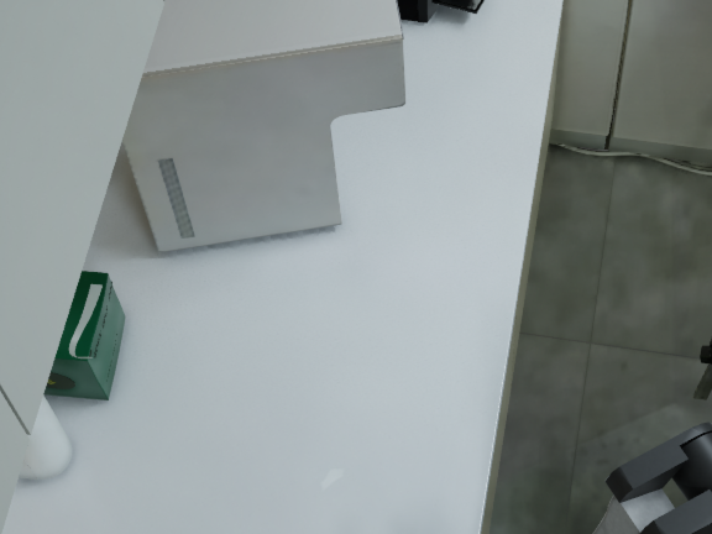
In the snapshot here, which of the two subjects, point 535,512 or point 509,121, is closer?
point 509,121

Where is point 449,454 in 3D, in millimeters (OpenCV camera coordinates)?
(110, 221, 1888)

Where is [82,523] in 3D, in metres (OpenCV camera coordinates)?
(-0.319, 0.299, 1.871)

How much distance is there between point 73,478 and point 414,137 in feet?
2.05

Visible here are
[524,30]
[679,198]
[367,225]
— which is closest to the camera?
[367,225]

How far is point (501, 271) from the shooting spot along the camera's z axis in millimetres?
2005

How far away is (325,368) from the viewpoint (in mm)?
1951

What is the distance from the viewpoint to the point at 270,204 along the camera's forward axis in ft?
6.46

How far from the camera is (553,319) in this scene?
9.596ft

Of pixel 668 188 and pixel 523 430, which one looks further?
pixel 668 188

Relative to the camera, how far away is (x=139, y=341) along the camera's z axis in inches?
78.10

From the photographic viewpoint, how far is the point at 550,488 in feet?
9.07

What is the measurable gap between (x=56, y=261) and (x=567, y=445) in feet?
5.72

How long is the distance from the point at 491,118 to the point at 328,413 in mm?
473

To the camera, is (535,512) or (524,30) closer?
(524,30)

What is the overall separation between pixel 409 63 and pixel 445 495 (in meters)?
0.62

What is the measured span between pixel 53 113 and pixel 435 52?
1095 millimetres

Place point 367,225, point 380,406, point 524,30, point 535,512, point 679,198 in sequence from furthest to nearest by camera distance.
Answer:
point 679,198
point 535,512
point 524,30
point 367,225
point 380,406

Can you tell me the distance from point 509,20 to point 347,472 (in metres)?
0.70

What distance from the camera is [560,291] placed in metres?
2.95

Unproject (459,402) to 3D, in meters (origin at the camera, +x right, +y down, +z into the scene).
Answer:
(0.124, 0.163, 1.920)

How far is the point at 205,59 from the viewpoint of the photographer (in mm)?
1712

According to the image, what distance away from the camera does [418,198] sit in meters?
2.06
